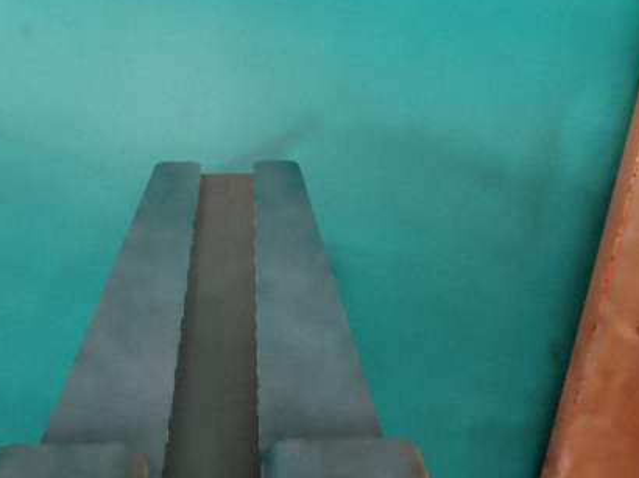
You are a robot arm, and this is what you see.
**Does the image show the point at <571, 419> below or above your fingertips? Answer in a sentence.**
In the image, the point at <571, 419> is below the fingertips.

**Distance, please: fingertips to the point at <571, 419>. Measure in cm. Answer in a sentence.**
The gap between the jaw tips and the point at <571, 419> is about 8.8 cm.

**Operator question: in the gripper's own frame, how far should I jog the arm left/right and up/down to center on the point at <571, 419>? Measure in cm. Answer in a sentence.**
In the tool frame, pointing the fingers straight at the point at <571, 419> calls for a shift of 5.7 cm right and 5.4 cm down.

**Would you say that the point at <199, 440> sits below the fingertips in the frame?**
Yes.

